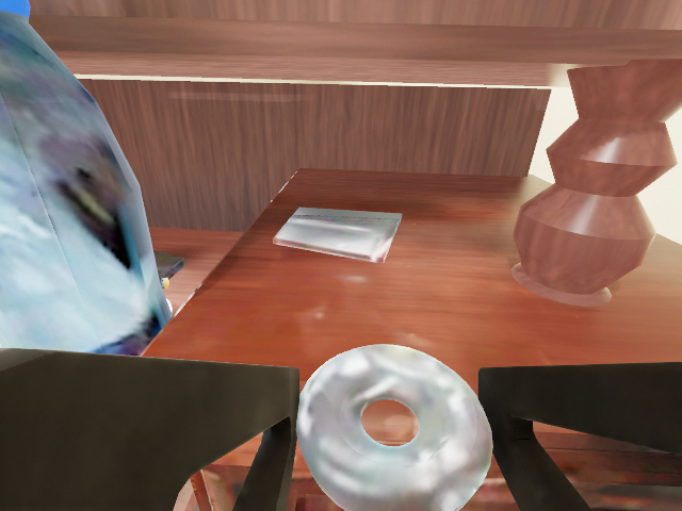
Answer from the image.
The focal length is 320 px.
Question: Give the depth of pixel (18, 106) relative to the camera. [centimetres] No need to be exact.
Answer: around 10 cm

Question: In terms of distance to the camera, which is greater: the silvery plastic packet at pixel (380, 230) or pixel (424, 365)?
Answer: the silvery plastic packet at pixel (380, 230)

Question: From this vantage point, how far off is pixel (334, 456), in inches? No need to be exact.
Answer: around 3 in

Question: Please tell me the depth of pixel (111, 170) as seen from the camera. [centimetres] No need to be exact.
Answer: around 12 cm

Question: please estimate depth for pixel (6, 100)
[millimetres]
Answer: around 96 mm

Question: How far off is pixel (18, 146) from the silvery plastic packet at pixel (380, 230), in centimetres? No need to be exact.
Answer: around 19 cm

